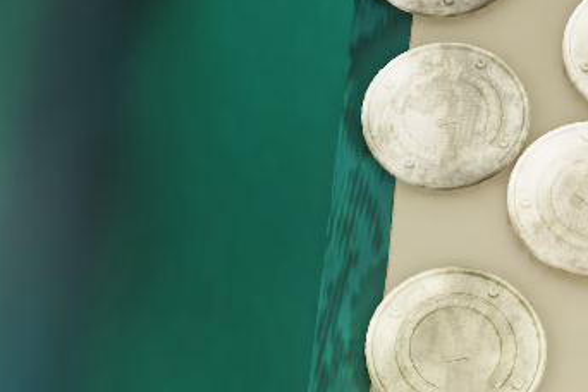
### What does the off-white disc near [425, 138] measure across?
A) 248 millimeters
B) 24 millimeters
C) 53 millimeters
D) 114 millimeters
D) 114 millimeters

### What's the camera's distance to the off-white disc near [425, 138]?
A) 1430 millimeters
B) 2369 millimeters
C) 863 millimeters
C) 863 millimeters

